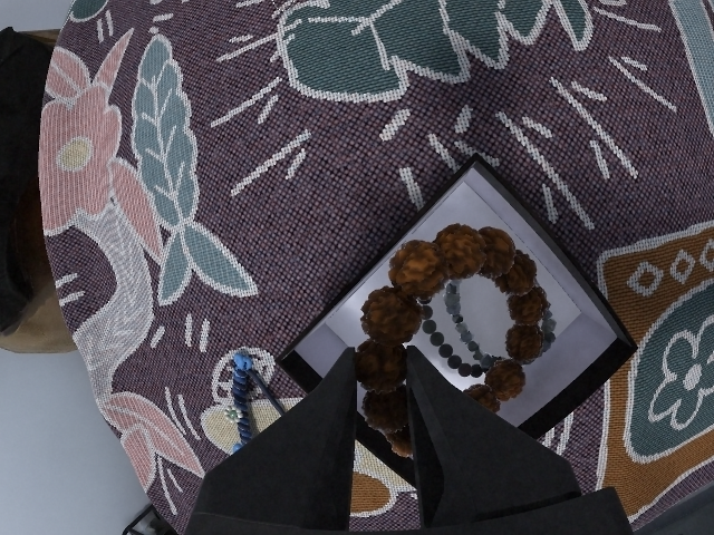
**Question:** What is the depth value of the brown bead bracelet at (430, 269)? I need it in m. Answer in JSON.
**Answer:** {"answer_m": 0.101}

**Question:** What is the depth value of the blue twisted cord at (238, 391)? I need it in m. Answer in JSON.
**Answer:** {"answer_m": 0.202}

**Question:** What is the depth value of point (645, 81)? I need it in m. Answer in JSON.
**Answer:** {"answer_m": 0.124}

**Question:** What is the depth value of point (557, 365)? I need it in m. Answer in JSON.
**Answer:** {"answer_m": 0.137}

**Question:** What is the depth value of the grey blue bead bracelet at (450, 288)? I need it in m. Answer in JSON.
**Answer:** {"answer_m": 0.159}

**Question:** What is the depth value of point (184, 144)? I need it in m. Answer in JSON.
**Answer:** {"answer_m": 0.200}

